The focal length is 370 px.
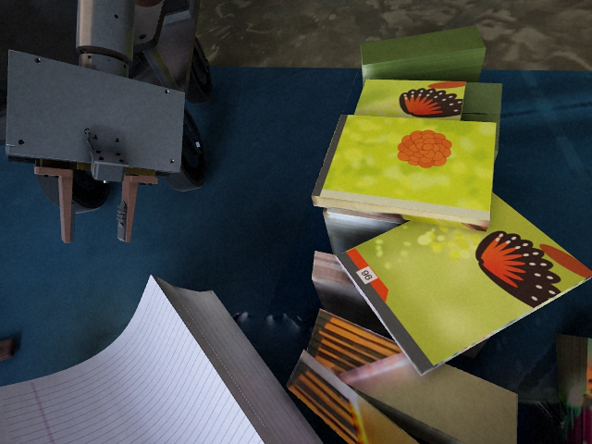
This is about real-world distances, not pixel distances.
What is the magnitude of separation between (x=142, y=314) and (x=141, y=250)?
1.249 ft

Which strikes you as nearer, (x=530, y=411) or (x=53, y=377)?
(x=53, y=377)

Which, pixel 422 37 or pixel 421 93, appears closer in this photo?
pixel 421 93

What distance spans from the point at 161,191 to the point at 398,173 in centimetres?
59.8

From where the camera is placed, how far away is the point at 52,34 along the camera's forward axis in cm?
58.0

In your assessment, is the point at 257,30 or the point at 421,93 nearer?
the point at 421,93

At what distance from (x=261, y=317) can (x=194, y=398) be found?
10.96 inches

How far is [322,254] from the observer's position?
20.10 inches

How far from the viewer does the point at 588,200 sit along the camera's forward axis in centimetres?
64.3

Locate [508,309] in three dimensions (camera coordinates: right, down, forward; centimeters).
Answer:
(23.4, 9.6, 40.3)

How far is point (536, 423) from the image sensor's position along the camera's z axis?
0.485 metres

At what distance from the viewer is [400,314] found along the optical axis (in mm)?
423

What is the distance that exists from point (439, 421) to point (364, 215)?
0.271 meters

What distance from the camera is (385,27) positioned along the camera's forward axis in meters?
1.070

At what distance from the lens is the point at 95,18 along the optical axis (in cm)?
32.6

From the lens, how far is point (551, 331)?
1.776 ft

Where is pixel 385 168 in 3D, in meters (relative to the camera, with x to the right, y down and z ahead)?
(0.125, -0.075, 0.514)

